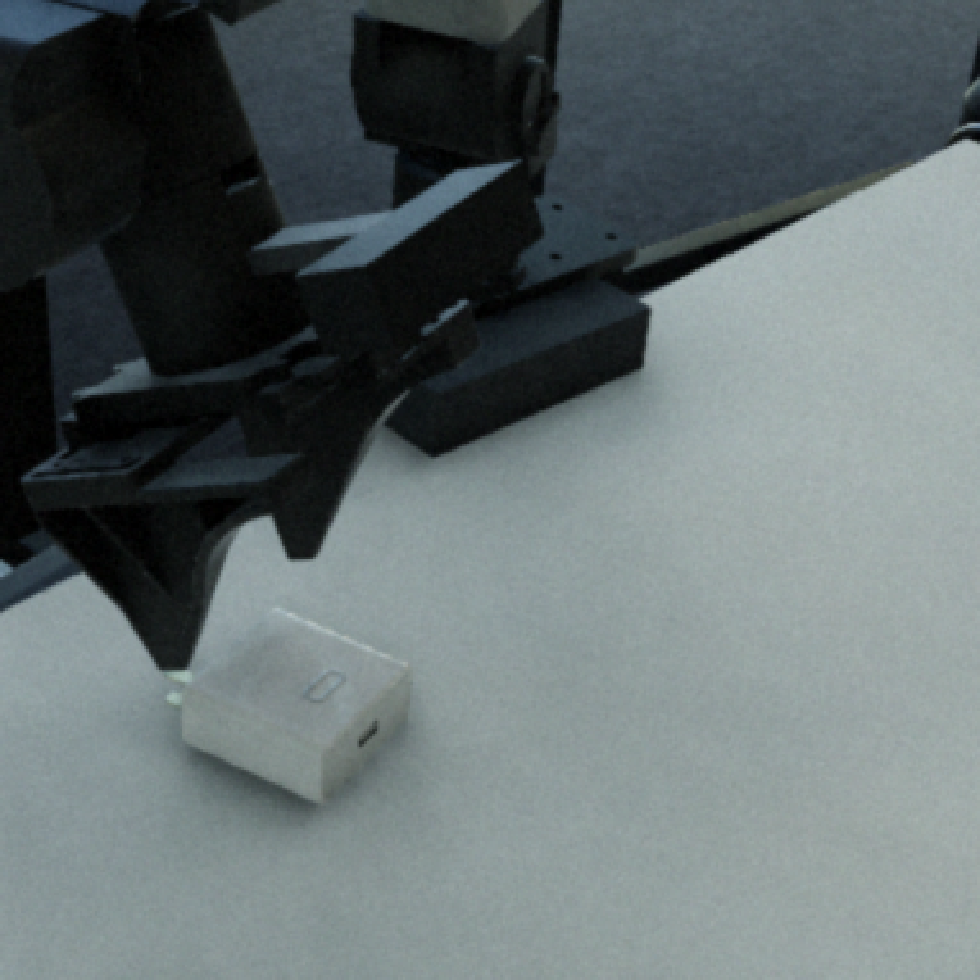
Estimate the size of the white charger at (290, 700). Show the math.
True span ≈ 6.9 cm
Opposite edges: (210, 663), (384, 743)
Span in the image = √((384 − 210)² + (743 − 663)²) = 192 px
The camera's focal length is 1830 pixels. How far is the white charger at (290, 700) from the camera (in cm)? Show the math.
Depth = focal length × true span / span in the image = 1830 × 6.9 / 192 = 65.8 cm
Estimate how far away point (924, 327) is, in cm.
100.3
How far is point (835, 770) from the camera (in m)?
0.70
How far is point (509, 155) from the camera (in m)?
0.82
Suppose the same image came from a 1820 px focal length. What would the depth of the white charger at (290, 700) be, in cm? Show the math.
Depth = focal length × true span / span in the image = 1820 × 6.9 / 192 = 65.4 cm
